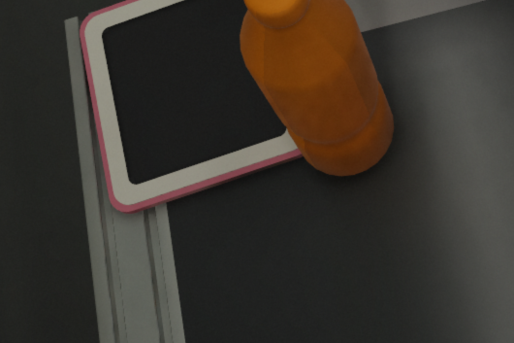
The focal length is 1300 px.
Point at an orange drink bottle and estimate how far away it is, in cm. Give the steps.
Location: (337, 70)
Edge pixels: (259, 87), (365, 46)
Apparent size = sqrt((365 - 259)**2 + (87 - 46)**2) = 114 px
Real size ~ 6.2 cm
Distance from the camera = focal length * real size / apparent size = 1300 * 6.2 / 114 = 70.7 cm
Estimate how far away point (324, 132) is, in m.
0.74
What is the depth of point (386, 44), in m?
0.86
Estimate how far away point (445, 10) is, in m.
0.85
